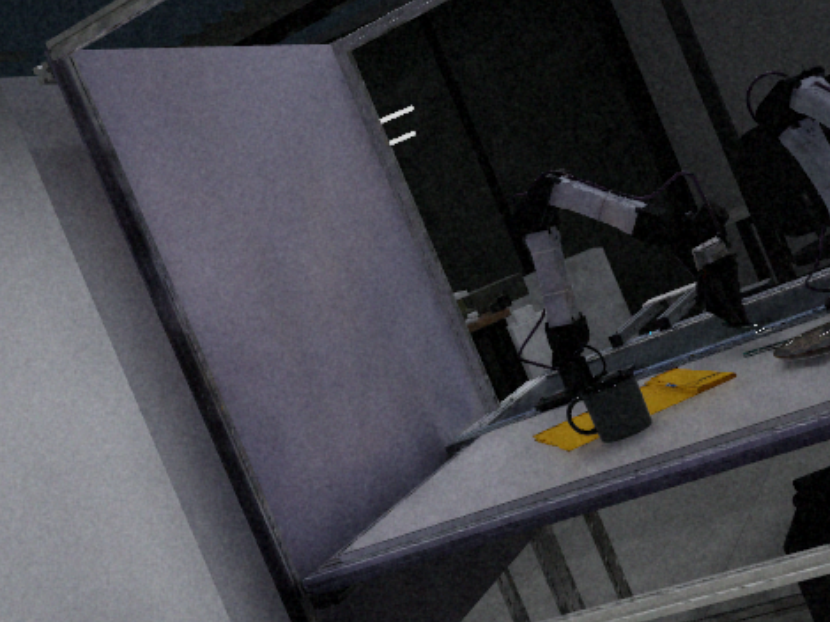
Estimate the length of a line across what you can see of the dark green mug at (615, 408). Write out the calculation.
True size ≈ 12.3 cm
Edges: (571, 427), (644, 397)
Size in pixels = √((644 − 571)² + (427 − 397)²) = 79 px
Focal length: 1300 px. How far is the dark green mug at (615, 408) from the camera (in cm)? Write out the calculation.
Depth = focal length × true size / size in pixels = 1300 × 12.3 / 79 = 202.4 cm
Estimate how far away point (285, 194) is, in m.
2.565
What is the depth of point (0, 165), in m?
2.138
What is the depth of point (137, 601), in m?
2.195
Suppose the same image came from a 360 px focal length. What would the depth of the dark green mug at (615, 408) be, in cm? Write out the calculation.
Depth = focal length × true size / size in pixels = 360 × 12.3 / 79 = 56.1 cm
